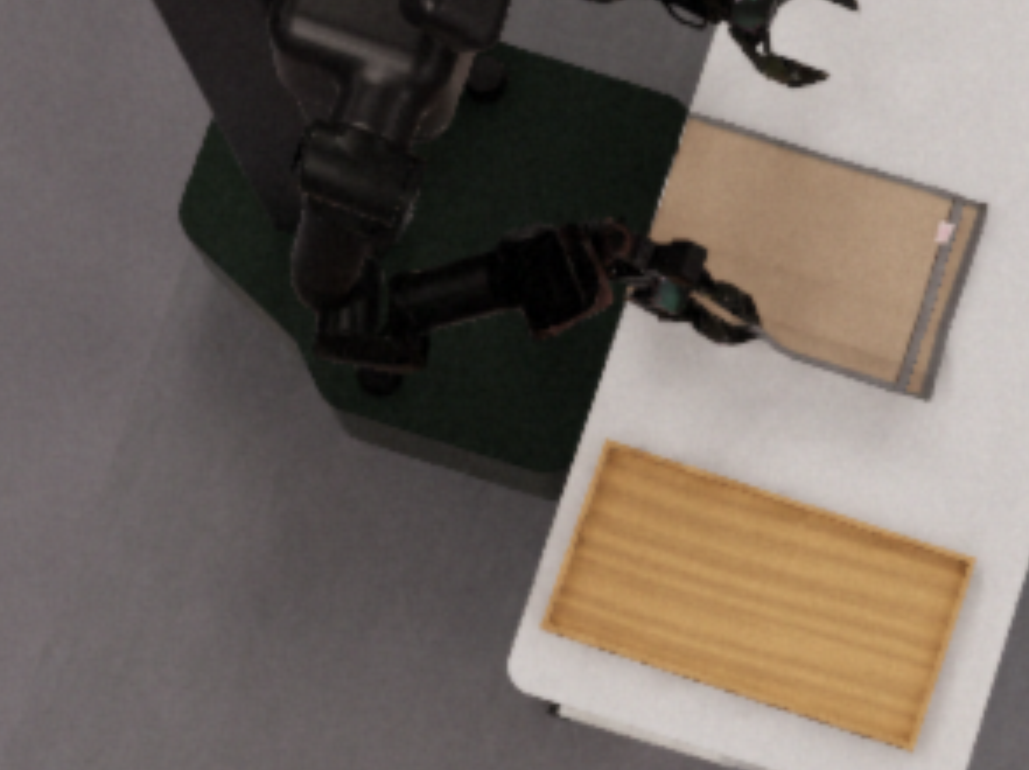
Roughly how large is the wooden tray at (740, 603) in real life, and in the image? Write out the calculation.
Physical size ≈ 48.1 cm
Edge pixels: (581, 535), (937, 653)
Apparent size = √((937 − 581)² + (653 − 535)²) = 375 px
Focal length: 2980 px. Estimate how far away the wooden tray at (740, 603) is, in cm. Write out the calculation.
Distance from the camera = focal length × physical size / apparent size = 2980 × 48.1 / 375 = 382.2 cm
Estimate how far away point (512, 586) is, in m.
4.63
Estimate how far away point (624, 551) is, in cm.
382.6
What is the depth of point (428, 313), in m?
3.62
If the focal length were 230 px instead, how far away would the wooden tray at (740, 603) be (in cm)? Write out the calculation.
Distance from the camera = focal length × physical size / apparent size = 230 × 48.1 / 375 = 29.5 cm
